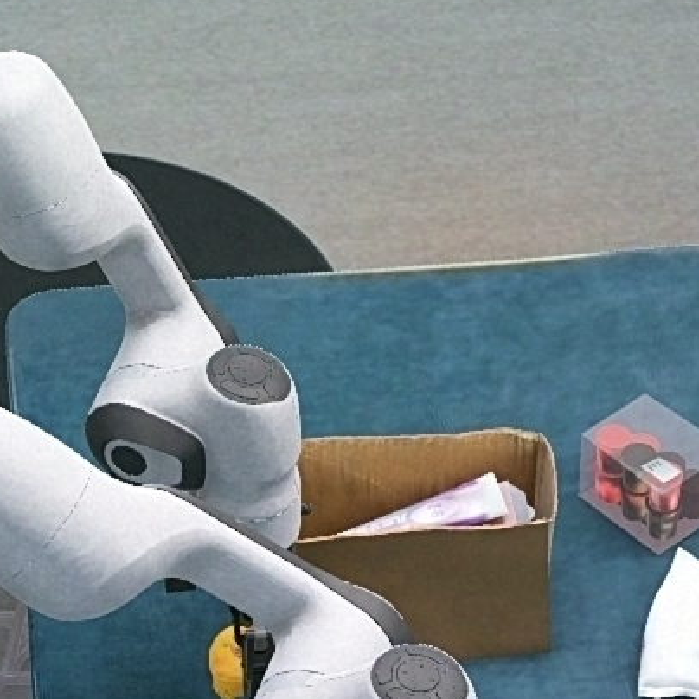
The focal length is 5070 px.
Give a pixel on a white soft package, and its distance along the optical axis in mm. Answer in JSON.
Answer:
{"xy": [679, 630], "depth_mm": 4485}

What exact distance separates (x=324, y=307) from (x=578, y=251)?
1262 mm

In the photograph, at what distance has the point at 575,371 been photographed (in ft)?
15.76

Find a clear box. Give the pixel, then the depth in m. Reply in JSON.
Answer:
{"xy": [670, 455], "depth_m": 4.597}

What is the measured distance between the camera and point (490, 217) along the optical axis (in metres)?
6.15

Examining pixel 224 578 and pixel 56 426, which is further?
pixel 56 426

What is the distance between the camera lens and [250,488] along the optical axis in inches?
166.45

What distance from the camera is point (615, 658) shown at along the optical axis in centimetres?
451.3

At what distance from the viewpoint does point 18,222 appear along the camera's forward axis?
4.09m

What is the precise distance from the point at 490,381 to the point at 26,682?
68.5cm

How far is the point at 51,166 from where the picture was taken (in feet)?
13.34

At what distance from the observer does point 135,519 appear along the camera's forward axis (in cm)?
368.5

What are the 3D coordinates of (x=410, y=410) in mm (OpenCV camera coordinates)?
(58, 58, 4762)

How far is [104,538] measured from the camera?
3659 mm

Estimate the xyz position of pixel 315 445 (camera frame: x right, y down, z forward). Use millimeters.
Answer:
(-30, 85, 4498)

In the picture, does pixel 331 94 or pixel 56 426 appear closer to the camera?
pixel 56 426

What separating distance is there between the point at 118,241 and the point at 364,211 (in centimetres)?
200.4

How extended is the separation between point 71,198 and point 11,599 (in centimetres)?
161.8
